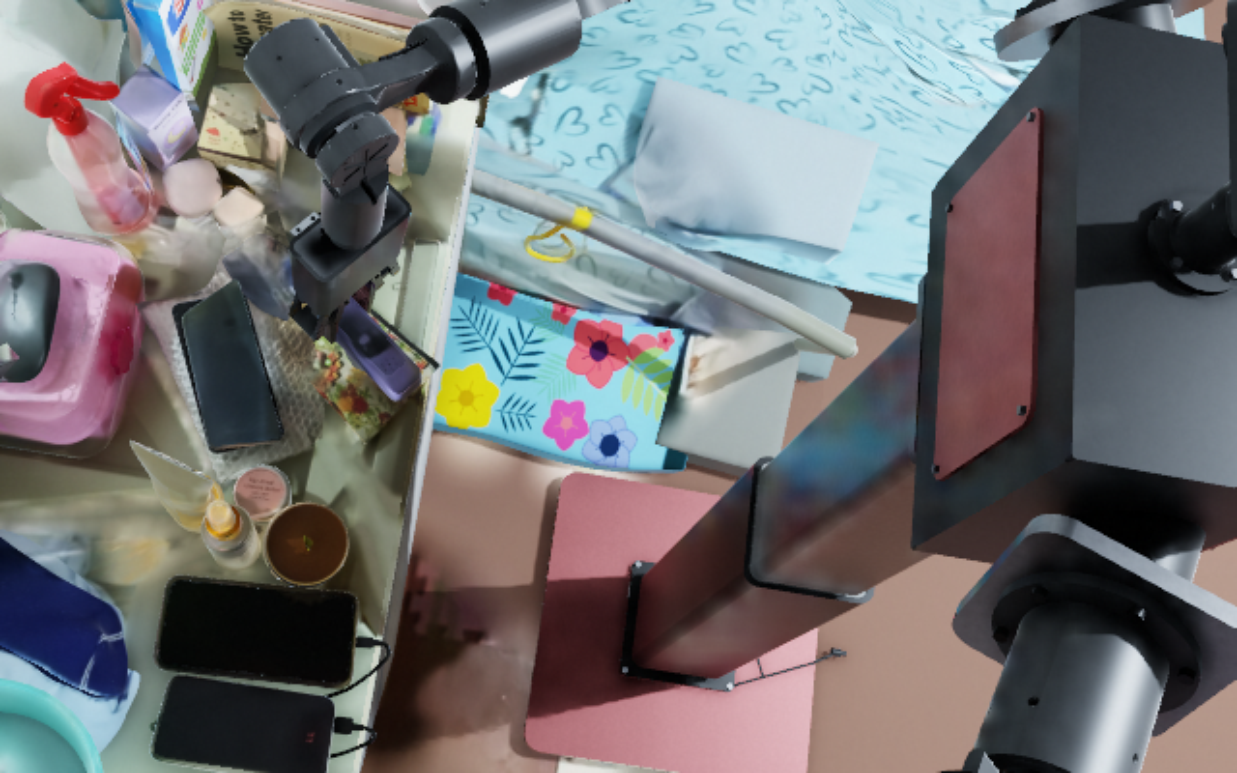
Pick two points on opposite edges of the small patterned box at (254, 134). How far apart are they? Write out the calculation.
Physical size ≈ 7.9 cm
Edges: (202, 123), (285, 142)
Size in the image = √((285 − 202)² + (142 − 123)²) = 85 px
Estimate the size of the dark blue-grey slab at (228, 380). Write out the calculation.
Physical size ≈ 14.6 cm
Edges: (205, 297), (247, 446)
Size in the image = √((247 − 205)² + (446 − 297)²) = 155 px
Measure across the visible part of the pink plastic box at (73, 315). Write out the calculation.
Physical size ≈ 20.0 cm
Edges: (73, 232), (73, 458)
Size in the image = 458 − 232 = 226 px
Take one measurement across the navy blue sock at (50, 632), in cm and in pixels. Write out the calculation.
Physical size ≈ 7.5 cm
Edges: (32, 664), (78, 587)
Size in the image = √((78 − 32)² + (664 − 587)²) = 90 px
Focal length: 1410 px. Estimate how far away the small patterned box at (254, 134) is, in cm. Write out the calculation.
Distance from the camera = focal length × physical size ÷ size in the image = 1410 × 7.9 ÷ 85 = 131.0 cm
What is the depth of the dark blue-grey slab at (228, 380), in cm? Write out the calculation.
Distance from the camera = focal length × physical size ÷ size in the image = 1410 × 14.6 ÷ 155 = 132.8 cm
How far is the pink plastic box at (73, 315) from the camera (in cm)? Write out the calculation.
Distance from the camera = focal length × physical size ÷ size in the image = 1410 × 20.0 ÷ 226 = 124.8 cm
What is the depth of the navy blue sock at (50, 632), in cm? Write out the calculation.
Distance from the camera = focal length × physical size ÷ size in the image = 1410 × 7.5 ÷ 90 = 117.5 cm
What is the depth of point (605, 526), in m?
2.384
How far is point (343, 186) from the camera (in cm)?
97.3
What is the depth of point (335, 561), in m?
1.210
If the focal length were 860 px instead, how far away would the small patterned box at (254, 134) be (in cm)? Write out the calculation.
Distance from the camera = focal length × physical size ÷ size in the image = 860 × 7.9 ÷ 85 = 79.9 cm
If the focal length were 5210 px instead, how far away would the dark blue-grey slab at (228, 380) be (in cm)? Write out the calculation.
Distance from the camera = focal length × physical size ÷ size in the image = 5210 × 14.6 ÷ 155 = 490.7 cm
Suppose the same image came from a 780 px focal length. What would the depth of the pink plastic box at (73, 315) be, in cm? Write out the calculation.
Distance from the camera = focal length × physical size ÷ size in the image = 780 × 20.0 ÷ 226 = 69.0 cm
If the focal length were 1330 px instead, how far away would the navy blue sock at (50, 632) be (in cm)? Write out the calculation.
Distance from the camera = focal length × physical size ÷ size in the image = 1330 × 7.5 ÷ 90 = 110.8 cm
